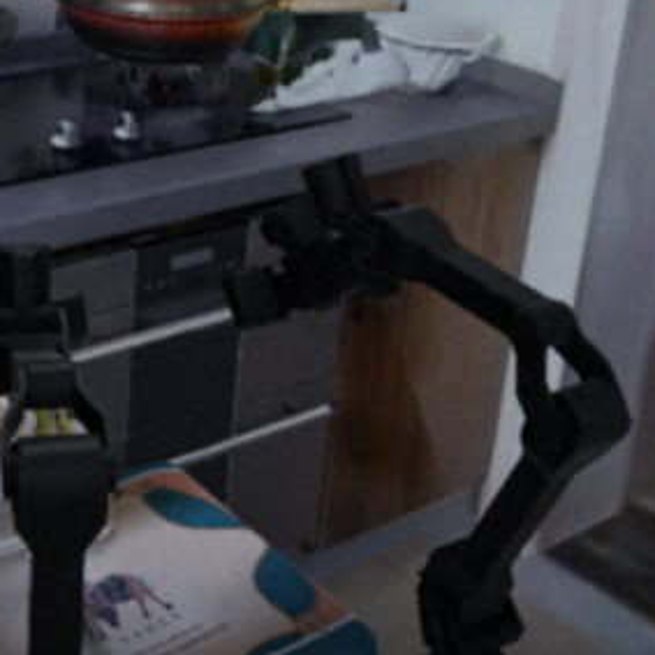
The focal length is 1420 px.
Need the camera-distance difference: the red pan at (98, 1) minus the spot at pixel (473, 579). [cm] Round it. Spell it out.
Sixty-three centimetres
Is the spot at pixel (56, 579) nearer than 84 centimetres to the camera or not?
Nope
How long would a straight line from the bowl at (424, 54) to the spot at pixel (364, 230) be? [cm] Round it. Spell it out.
Ninety-nine centimetres
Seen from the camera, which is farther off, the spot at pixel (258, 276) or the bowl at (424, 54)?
The bowl at (424, 54)
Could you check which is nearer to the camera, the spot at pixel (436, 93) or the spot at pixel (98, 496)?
The spot at pixel (98, 496)
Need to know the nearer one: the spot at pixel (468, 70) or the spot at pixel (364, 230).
The spot at pixel (364, 230)
